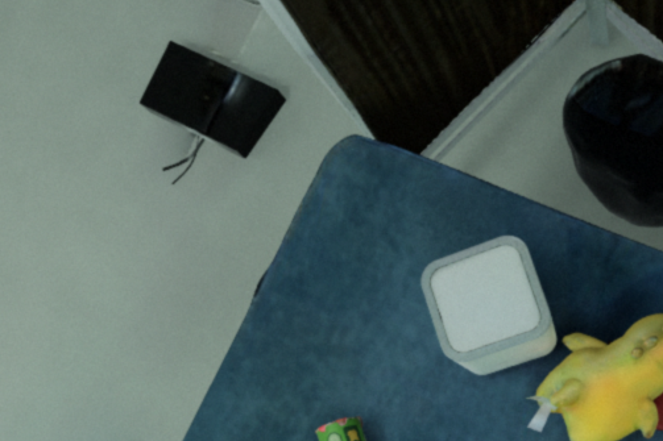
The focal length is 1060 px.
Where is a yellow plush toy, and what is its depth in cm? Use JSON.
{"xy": [596, 383], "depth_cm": 135.3}
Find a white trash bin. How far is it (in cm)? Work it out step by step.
Pixel: (509, 323)
Opposite edges: (433, 325), (541, 289)
Size in pixels = sqrt((541 - 433)^2 + (325 - 289)^2) = 114 px
Actual size ≈ 14.1 cm
Distance from the camera = focal length * actual size / size in pixels = 1060 * 14.1 / 114 = 131.1 cm
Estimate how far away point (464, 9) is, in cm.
178.3
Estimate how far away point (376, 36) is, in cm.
164.6
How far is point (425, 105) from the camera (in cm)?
193.9
